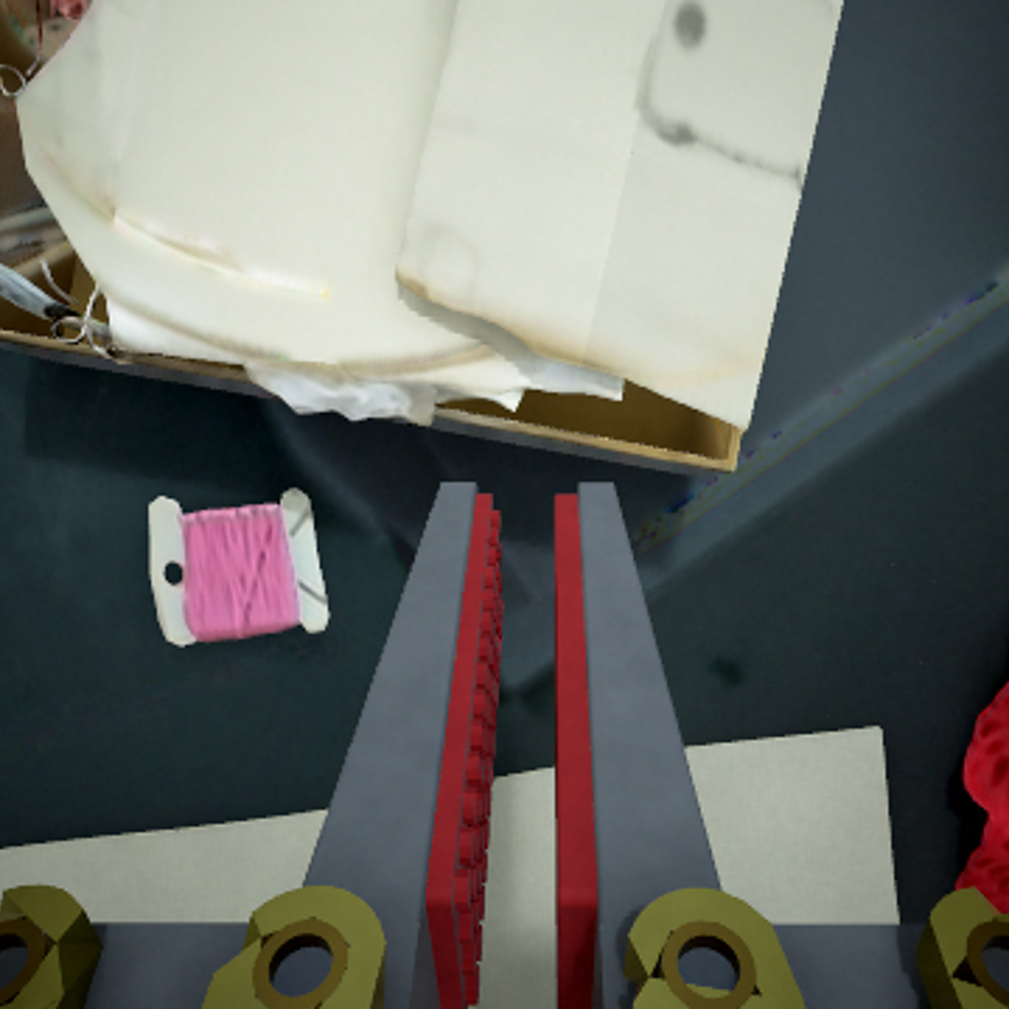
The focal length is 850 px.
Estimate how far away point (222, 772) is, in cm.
22.0
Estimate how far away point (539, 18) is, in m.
0.153
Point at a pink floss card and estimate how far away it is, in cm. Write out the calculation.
Position in the image: (239, 570)
Opposite edges: (152, 573), (316, 556)
Apparent size = √((316 - 152)² + (573 - 556)²) = 165 px
Real size ≈ 4.1 cm
Depth = focal length · real size / apparent size = 850 · 4.1 / 165 = 21.1 cm
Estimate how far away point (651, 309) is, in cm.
15.6
